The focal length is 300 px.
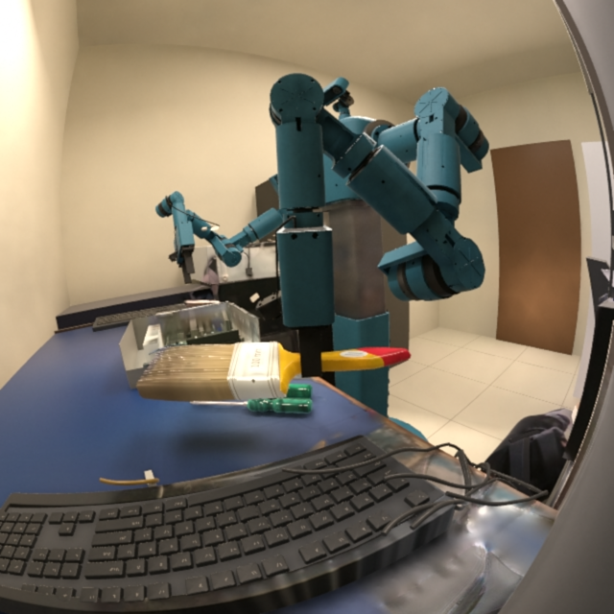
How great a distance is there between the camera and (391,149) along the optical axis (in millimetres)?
649

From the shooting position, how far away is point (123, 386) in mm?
523

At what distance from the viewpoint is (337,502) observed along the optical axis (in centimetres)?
21.1

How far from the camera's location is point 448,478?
25.0cm

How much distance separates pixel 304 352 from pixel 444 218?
244mm

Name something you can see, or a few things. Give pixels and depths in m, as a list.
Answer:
- thin cable (285, 470): 0.226 m
- paintbrush (280, 366): 0.331 m
- green handled screwdriver (292, 402): 0.416 m

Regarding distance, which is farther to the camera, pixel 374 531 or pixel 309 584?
pixel 374 531

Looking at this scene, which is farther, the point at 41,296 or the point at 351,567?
the point at 41,296

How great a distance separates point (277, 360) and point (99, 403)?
0.387 metres

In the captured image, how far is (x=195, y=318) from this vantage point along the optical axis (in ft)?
2.665

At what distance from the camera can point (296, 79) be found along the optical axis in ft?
0.802

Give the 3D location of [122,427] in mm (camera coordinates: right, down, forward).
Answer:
(-285, 186, 375)

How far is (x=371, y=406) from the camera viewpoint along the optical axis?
0.950 m

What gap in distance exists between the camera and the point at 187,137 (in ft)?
5.462

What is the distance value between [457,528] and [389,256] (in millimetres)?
386

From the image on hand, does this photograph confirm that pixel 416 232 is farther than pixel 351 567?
Yes

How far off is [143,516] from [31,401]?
494mm

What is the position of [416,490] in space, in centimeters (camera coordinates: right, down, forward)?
(9.1, 15.2, 20.3)
